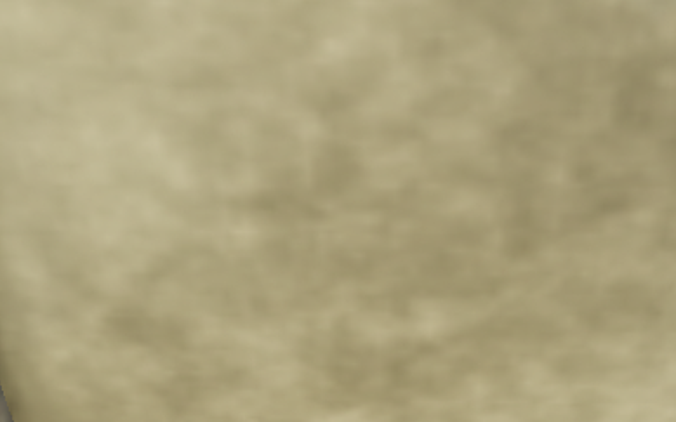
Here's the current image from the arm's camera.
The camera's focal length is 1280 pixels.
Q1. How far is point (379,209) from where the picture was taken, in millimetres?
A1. 66 millimetres.

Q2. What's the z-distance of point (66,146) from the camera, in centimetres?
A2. 6.4 centimetres.

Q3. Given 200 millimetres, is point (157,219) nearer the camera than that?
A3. Yes.

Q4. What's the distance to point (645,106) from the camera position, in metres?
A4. 0.061 metres.

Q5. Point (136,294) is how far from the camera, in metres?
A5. 0.071 metres.

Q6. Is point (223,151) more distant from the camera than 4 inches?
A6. No.

